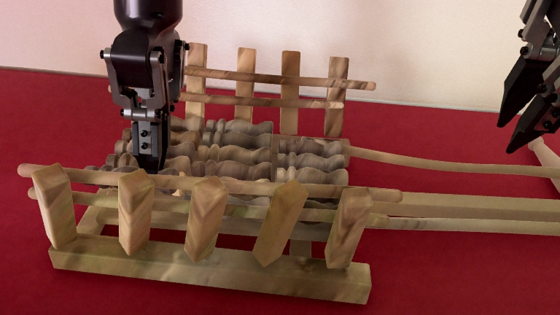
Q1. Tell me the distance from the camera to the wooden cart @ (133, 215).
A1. 0.308 metres

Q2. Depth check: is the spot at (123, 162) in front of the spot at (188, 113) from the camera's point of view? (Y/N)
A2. Y

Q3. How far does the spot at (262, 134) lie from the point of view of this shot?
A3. 0.454 metres

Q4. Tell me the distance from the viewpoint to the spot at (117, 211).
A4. 0.383 metres

